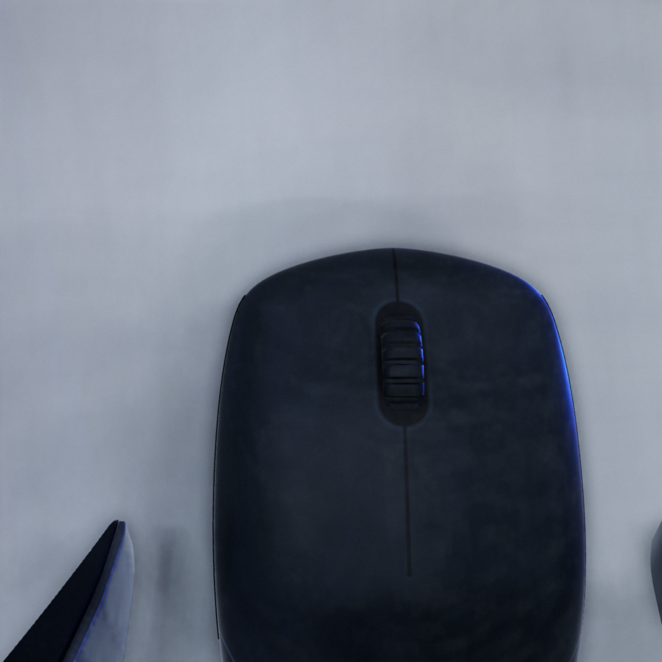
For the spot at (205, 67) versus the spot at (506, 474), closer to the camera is the spot at (506, 474).
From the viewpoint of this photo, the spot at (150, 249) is 14 cm away.
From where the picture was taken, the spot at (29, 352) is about 14 cm away.
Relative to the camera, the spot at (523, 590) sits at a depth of 11 cm.
